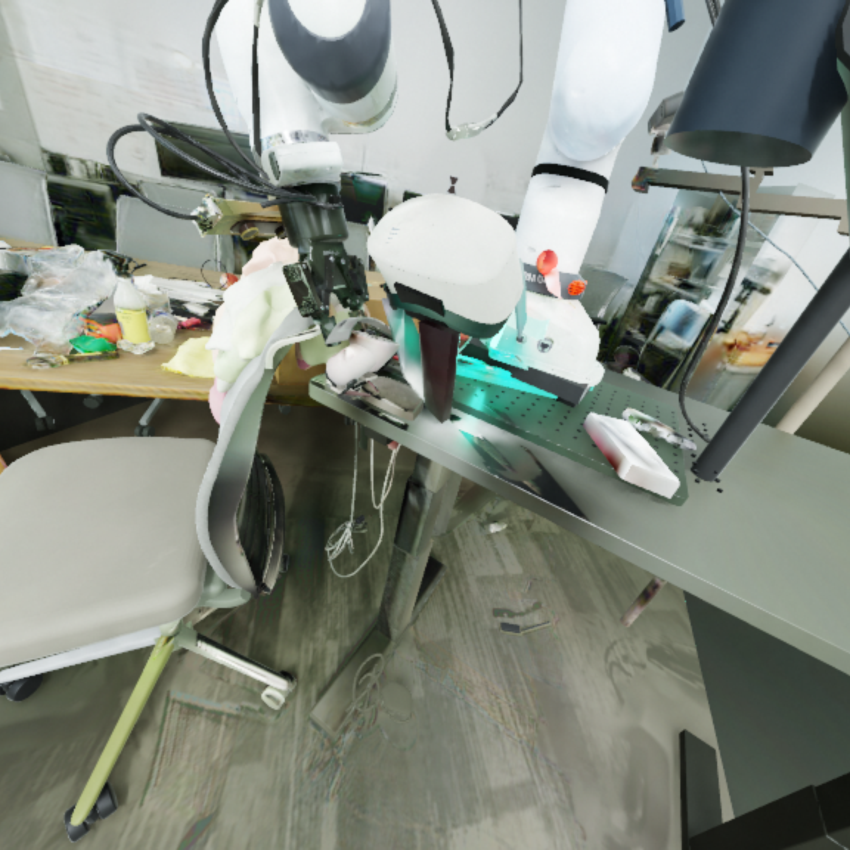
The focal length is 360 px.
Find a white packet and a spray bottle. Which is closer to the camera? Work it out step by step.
White packet: at (632, 459), depth ≈ 41.3 cm
Spray bottle: at (129, 315), depth ≈ 95.3 cm
Compare the depths: 41.3 < 95.3
Closer to the camera: white packet
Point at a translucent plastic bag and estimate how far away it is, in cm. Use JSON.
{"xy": [93, 284], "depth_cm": 91.7}
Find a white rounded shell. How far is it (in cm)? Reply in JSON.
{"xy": [477, 300], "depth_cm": 37.4}
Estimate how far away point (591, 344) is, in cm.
54.3
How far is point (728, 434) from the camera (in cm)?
46.1
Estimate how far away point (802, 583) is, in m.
0.36
